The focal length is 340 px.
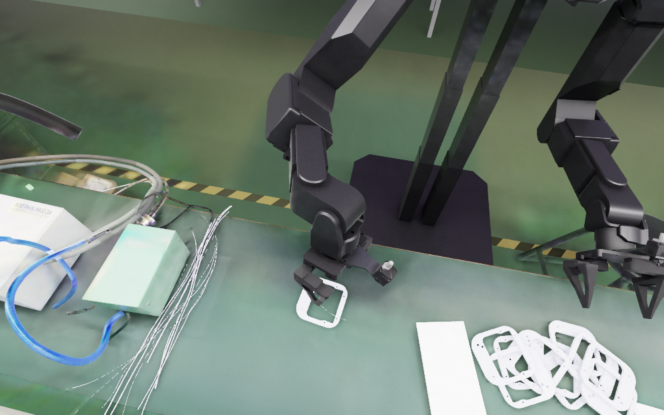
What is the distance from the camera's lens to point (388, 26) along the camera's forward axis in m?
0.620

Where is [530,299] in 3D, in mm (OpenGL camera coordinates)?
(394, -183, -683)

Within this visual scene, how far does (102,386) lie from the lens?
0.577 meters

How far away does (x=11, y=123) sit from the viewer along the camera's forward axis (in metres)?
1.587

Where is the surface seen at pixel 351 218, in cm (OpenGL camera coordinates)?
(2.7, -1.5, -48.9)

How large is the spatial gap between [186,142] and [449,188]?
148.8cm

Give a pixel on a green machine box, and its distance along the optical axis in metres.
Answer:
(155, 273), 0.591 metres

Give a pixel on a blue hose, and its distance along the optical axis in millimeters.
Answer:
(9, 297), 496 millimeters

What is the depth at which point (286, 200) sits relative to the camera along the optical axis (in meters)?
1.752

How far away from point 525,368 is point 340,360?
1.077ft

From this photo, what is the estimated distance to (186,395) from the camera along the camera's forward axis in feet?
1.880

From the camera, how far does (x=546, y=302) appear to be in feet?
2.233

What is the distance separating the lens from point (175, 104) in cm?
214.6

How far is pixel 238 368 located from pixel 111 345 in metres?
0.233

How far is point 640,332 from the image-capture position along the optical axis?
2.140 feet

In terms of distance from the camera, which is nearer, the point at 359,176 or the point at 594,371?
the point at 594,371

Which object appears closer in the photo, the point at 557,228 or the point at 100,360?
the point at 100,360

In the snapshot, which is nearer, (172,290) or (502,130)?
(172,290)

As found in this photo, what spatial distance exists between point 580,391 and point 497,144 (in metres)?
1.690

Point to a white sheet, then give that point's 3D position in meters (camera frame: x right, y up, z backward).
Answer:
(458, 372), at (0.220, -0.288, -0.600)
